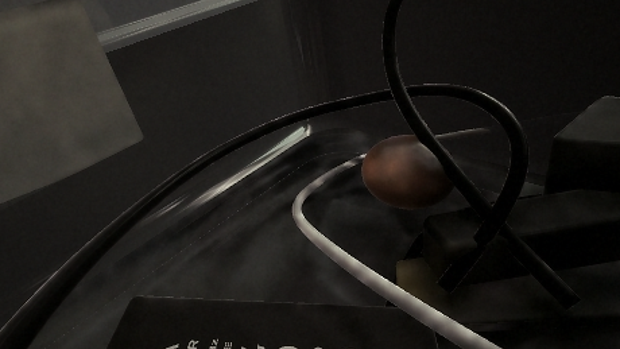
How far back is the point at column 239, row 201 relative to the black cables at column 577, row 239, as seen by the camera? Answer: 8.6 cm.
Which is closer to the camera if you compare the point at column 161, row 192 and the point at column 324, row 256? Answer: The point at column 161, row 192.
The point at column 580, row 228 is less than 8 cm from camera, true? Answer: No.
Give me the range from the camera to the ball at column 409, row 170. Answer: 12.9 cm.
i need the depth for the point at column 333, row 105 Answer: 18.3 cm.
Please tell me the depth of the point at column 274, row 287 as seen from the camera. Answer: 15.1 cm.
